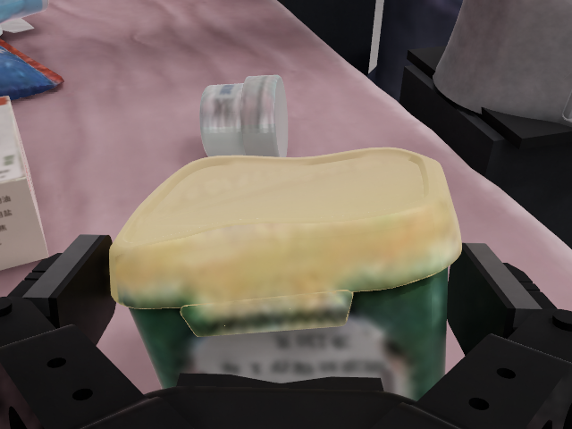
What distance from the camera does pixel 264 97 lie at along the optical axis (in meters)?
0.34

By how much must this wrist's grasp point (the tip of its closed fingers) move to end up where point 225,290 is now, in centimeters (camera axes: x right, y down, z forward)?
(-1.2, 0.4, -2.6)

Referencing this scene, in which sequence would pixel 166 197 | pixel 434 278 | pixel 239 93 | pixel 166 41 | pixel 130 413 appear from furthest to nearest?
pixel 166 41
pixel 239 93
pixel 166 197
pixel 434 278
pixel 130 413

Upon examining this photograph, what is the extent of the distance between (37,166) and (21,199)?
0.342ft

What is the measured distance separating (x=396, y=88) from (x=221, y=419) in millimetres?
733

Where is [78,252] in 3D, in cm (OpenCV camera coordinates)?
(-4.7, 0.9, 13.2)

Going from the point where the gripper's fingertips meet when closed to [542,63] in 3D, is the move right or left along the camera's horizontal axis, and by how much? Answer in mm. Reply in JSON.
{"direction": "right", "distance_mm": 178}

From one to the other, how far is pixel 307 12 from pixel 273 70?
14.95 inches

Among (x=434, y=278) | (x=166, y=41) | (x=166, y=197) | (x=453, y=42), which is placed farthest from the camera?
(x=166, y=41)

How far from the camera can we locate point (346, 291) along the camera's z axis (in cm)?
12.4

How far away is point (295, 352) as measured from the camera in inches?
5.31

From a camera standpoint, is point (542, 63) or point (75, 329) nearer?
point (75, 329)

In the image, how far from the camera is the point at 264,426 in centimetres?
7.8

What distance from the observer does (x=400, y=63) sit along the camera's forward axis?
2.452ft

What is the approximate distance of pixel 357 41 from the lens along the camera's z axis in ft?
2.94

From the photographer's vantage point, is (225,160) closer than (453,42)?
Yes

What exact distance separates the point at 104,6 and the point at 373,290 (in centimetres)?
60.9

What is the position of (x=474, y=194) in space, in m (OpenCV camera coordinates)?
(0.113, -0.012, 0.356)

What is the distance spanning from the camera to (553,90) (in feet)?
1.35

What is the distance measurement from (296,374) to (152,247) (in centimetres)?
4.4

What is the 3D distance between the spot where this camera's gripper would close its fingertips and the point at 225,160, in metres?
0.05

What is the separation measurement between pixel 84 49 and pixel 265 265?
0.47 meters

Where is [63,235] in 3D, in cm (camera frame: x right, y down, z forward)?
(-12.0, 1.1, 31.7)

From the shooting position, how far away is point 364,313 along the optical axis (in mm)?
129

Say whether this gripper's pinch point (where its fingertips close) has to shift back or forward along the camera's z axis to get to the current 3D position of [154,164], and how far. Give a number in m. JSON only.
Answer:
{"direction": "forward", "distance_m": 0.221}

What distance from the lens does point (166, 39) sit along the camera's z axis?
0.56 m

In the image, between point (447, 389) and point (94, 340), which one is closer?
point (447, 389)
